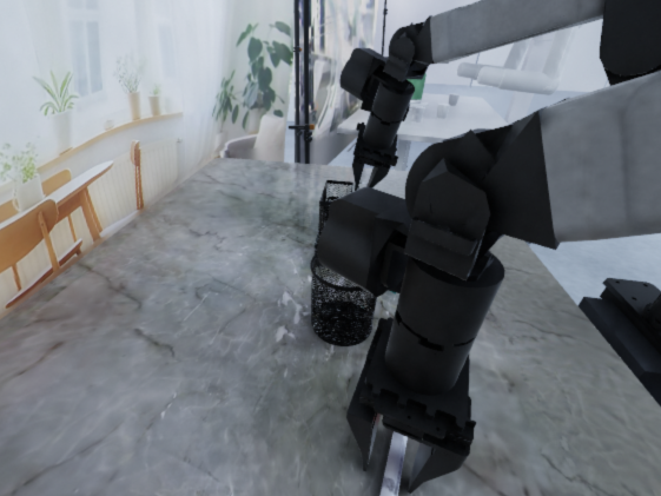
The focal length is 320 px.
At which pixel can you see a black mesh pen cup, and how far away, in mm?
[335, 338], 393 mm

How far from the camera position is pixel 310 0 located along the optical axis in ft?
4.517

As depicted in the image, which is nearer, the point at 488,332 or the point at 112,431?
the point at 112,431

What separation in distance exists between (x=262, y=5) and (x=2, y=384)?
3.578 ft

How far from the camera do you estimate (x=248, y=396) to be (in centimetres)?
33.2

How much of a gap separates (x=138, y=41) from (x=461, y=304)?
2.331 ft

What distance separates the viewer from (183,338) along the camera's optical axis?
1.285 ft

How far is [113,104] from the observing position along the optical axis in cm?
55.1

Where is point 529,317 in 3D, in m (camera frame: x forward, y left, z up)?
(0.466, -0.285, -0.101)

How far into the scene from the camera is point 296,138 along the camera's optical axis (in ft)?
4.885

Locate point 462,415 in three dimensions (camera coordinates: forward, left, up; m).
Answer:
(0.225, -0.092, -0.118)

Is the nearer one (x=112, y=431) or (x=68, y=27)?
(x=112, y=431)

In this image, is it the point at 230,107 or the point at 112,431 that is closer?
the point at 112,431

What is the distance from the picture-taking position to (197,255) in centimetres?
54.9

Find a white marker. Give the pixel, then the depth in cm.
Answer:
[394,480], 26.4 cm

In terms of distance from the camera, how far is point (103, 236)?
582mm

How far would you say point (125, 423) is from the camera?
0.299 meters

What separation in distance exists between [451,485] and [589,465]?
0.447 feet

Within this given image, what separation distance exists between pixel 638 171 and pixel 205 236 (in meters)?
0.599
